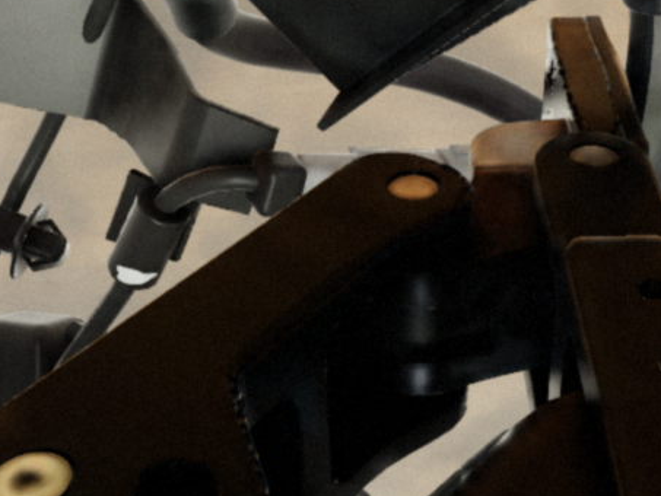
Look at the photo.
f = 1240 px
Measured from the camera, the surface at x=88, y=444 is 88 millimeters away.
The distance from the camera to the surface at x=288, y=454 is 109 millimeters.
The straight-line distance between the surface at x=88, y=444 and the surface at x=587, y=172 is 55 millimeters.
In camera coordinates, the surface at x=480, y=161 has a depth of 131 millimeters.
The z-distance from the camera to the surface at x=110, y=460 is 86 millimeters.
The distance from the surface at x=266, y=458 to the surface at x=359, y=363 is 22 millimeters.
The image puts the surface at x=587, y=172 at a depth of 118 millimeters.
